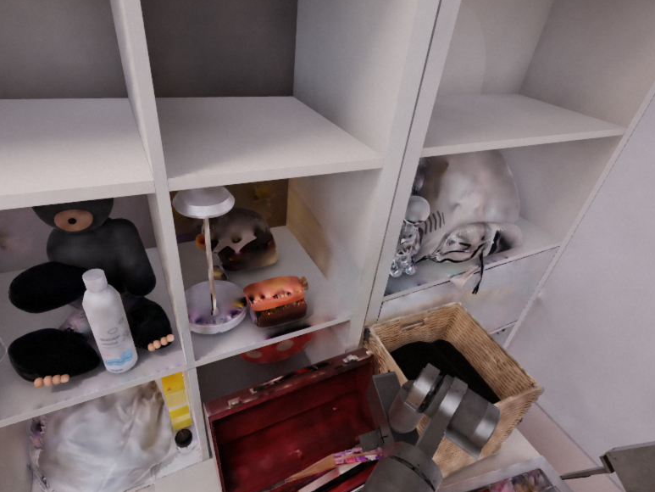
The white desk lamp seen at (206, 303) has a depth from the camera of 75.8 centimeters.
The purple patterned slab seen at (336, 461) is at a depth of 72.3 centimeters.
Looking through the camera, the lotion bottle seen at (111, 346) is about 59.3 centimeters away.
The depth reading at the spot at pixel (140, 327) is 64.9 centimeters.
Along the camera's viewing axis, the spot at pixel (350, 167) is 59.4 centimeters out.
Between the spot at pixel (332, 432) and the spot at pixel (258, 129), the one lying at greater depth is the spot at pixel (332, 432).
